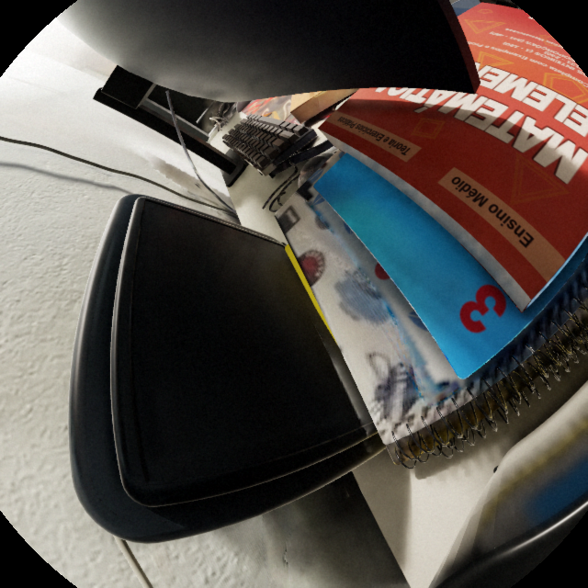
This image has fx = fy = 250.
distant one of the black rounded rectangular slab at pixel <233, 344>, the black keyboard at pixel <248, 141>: The black keyboard
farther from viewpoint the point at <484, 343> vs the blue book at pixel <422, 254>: The blue book at pixel <422, 254>
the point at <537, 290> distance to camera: 55 mm
